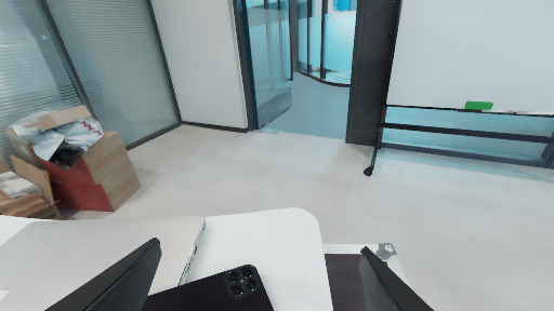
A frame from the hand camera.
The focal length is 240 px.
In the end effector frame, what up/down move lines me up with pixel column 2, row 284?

0.207 metres down

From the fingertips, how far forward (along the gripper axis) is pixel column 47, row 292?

0.119 metres

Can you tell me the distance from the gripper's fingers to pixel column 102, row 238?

0.403 metres

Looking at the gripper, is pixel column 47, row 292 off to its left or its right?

left

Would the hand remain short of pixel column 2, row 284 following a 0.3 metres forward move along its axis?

no

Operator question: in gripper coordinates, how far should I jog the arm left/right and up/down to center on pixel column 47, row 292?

0.295 metres left and 0.204 metres down

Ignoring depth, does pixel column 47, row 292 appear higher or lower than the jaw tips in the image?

lower

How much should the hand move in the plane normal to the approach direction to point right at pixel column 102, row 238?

0.284 metres left and 0.196 metres down

